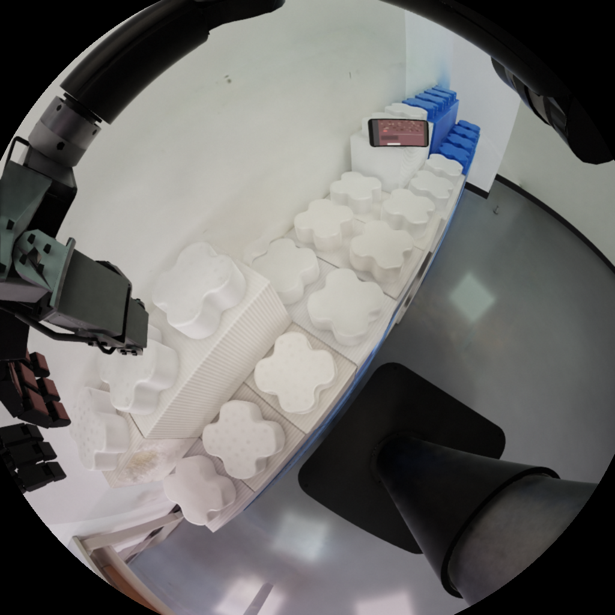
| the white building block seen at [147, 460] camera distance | 29 centimetres. |
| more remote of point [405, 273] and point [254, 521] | Point [254, 521]. |
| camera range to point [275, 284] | 44 centimetres. |
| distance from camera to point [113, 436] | 22 centimetres. |
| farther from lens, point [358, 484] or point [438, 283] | Point [438, 283]. |
